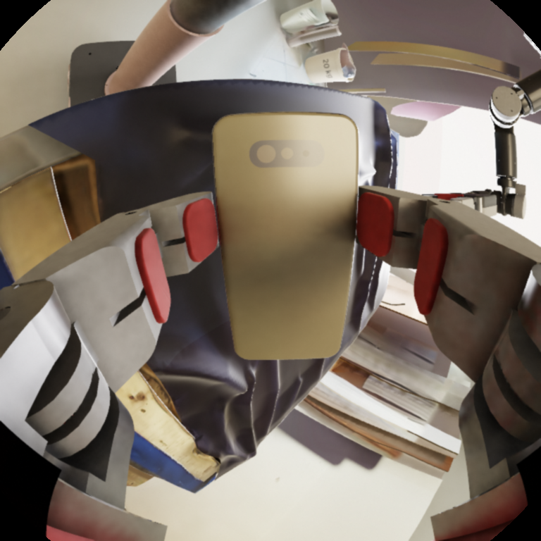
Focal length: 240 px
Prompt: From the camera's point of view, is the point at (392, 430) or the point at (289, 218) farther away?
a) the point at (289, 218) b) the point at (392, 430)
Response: b)

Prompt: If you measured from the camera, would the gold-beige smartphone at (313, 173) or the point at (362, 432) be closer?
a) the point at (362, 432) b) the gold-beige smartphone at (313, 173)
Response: b)

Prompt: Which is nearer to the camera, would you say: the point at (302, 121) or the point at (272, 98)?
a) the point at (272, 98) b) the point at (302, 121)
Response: b)

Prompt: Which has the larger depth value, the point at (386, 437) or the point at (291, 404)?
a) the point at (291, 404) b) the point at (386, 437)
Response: b)

